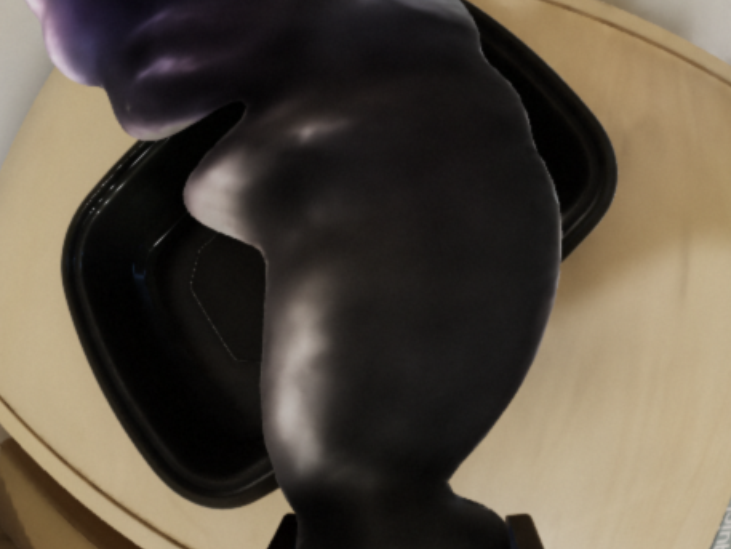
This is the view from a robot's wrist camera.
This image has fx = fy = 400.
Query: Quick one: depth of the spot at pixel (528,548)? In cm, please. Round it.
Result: 7 centimetres
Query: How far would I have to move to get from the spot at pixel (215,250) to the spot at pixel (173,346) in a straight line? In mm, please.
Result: 51 millimetres
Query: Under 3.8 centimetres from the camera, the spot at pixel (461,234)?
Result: No
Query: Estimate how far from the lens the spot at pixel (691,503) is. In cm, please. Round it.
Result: 13 centimetres
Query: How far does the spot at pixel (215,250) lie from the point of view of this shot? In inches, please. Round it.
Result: 7 inches
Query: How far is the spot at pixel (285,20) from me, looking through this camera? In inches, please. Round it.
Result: 4 inches
